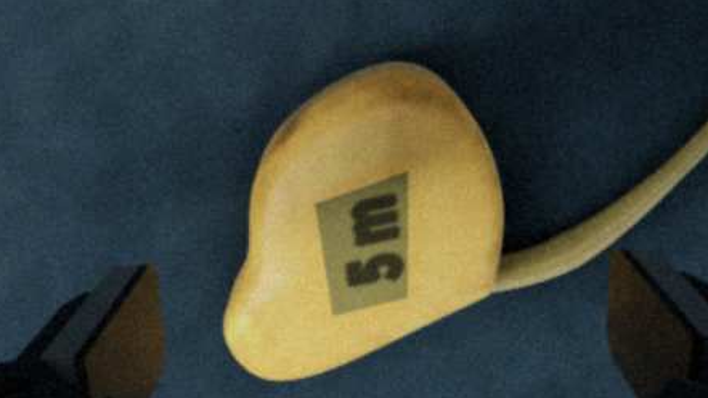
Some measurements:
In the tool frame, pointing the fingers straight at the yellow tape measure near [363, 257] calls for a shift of 4 mm left and 14 mm down.
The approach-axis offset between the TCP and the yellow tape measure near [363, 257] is 50 mm.
